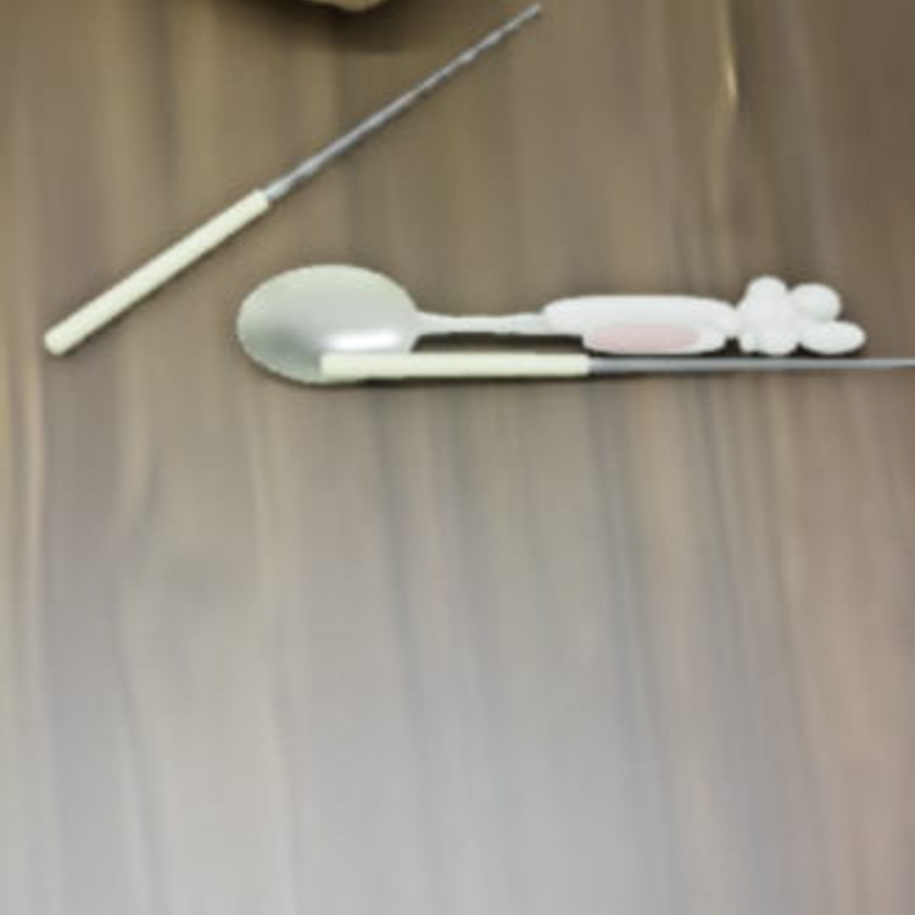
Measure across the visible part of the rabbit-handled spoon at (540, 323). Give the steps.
Real size ≈ 18.5 cm
Opposite edges: (237, 323), (852, 323)
Size in pixels = 852 - 237 = 615 px
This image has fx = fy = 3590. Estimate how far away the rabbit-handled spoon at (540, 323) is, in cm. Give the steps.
Depth = focal length * real size / size in pixels = 3590 * 18.5 / 615 = 108.0 cm
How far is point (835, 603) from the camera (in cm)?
106.8
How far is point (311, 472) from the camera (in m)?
1.062
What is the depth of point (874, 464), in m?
1.084
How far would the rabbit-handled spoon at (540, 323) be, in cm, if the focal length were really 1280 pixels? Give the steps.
Depth = focal length * real size / size in pixels = 1280 * 18.5 / 615 = 38.5 cm
